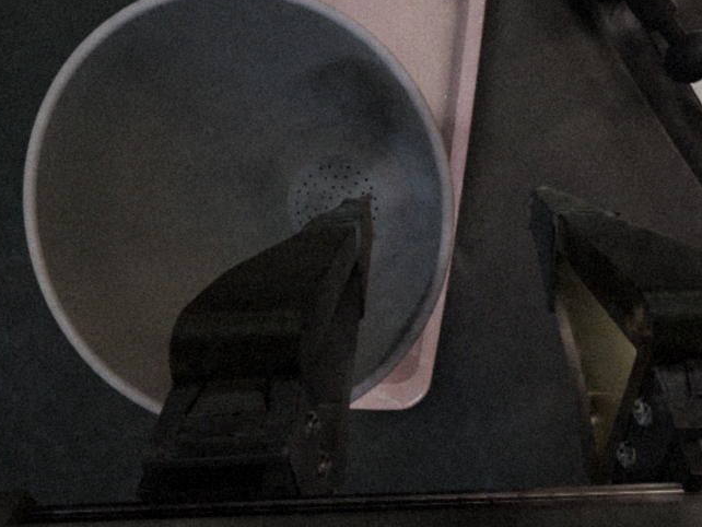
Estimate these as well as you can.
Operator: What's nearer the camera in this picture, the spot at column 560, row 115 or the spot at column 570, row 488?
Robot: the spot at column 570, row 488
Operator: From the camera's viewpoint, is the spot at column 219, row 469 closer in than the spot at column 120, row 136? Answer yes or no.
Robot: yes
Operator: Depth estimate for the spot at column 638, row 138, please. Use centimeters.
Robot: about 22 centimetres
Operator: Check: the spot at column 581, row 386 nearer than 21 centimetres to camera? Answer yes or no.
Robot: yes
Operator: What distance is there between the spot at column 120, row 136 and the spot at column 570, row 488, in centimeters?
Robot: about 18 centimetres
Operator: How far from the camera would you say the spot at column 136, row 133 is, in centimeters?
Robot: about 19 centimetres
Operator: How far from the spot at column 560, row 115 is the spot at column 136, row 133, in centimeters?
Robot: about 17 centimetres
